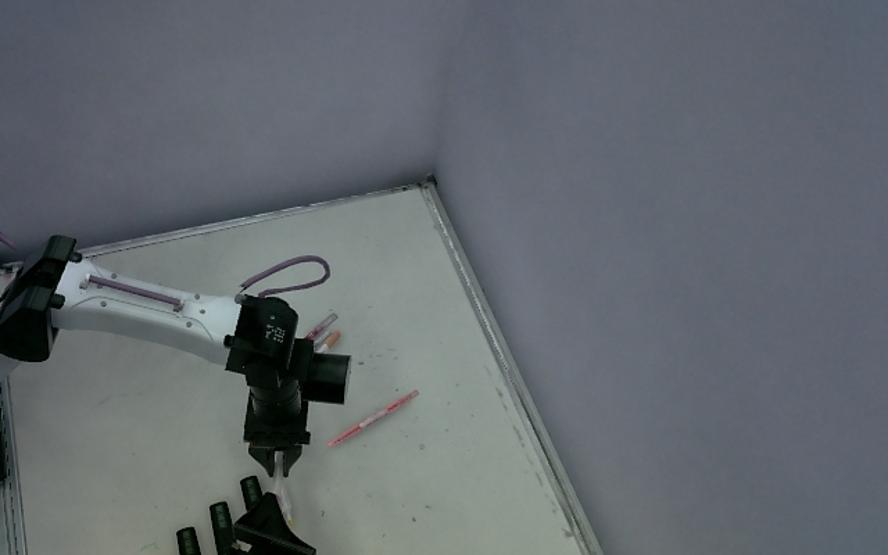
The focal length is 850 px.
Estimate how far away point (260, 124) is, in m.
1.325
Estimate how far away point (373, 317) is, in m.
1.363
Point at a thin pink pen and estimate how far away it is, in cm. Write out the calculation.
Position in the image: (333, 443)
Edge pixels: (327, 446), (399, 403)
Span in pixels = √((399 - 327)² + (446 - 403)²) = 84 px
Real span ≈ 12.4 cm
Depth = focal length × real span / span in pixels = 850 × 12.4 / 84 = 125.5 cm
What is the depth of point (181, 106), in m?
1.241
